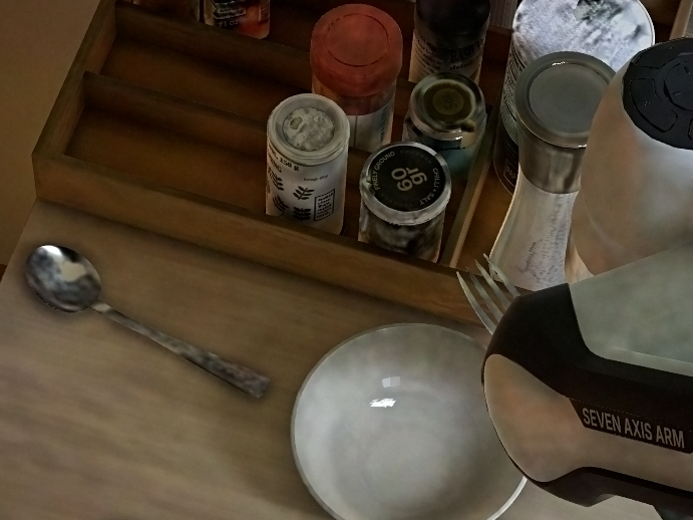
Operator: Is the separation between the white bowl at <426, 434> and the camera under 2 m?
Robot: Yep.
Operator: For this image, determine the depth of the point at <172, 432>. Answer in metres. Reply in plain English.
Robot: Looks like 1.60 m.
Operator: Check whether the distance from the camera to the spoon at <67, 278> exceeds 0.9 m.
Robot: Yep.
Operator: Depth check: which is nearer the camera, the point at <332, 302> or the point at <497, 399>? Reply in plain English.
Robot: That's the point at <497, 399>.
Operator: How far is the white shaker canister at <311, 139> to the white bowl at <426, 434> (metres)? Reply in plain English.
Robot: My estimate is 0.19 m.
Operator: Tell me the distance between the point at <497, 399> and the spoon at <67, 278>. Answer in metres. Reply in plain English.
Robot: I get 0.53 m.
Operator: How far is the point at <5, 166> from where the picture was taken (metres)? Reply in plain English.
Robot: 2.78 m, roughly.
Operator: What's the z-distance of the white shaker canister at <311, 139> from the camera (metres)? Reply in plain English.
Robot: I'd estimate 1.57 m.
